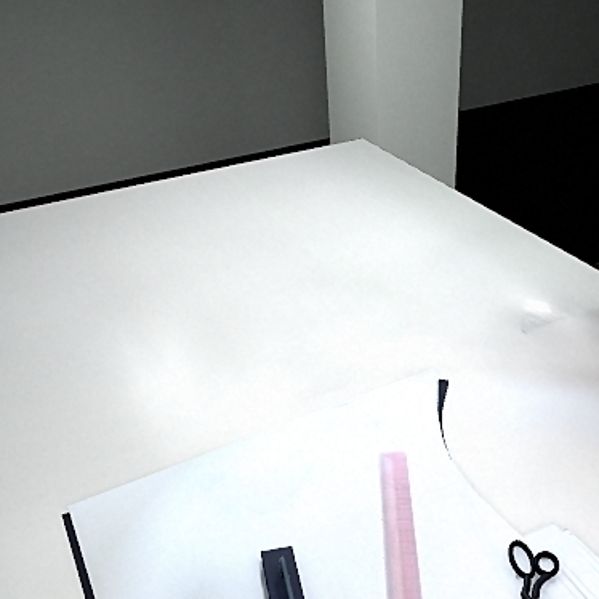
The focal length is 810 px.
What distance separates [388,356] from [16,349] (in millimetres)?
852

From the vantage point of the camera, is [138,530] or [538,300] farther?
[538,300]

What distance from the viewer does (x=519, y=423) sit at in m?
1.49

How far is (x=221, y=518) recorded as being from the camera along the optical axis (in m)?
1.31

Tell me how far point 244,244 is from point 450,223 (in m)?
0.58

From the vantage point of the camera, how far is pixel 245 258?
2.22 metres

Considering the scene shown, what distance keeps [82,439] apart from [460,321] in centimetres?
86.7

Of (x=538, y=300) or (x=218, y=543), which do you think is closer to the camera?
(x=218, y=543)

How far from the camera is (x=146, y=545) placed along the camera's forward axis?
49.81 inches

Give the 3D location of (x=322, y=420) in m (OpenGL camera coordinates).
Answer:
(0.045, -0.232, -1.533)

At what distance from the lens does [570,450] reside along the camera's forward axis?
1.41 meters

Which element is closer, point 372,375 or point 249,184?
point 372,375

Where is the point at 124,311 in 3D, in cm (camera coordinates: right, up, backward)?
(-42.8, -3.3, -200.4)

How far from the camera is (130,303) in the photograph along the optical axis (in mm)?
2039

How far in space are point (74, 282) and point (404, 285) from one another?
863 millimetres

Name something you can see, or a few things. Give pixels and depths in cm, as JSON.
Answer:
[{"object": "pink clear long ruler", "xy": [391, 490], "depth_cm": 133.8}]

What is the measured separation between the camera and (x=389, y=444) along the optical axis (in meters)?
1.45

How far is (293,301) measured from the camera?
1.98 m
